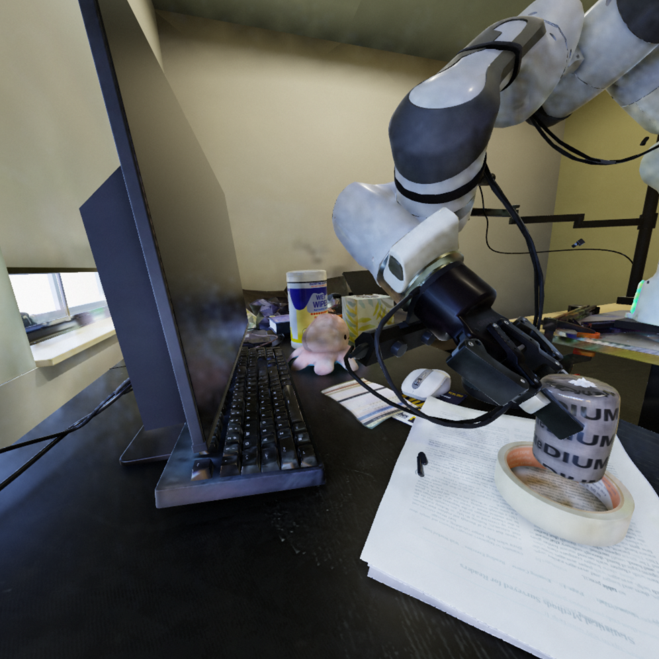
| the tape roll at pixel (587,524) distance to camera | 0.207 meters |
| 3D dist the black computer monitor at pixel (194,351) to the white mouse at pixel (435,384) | 0.367 meters |
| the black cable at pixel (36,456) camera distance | 0.320 meters |
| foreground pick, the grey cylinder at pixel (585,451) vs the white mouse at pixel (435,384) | The grey cylinder |
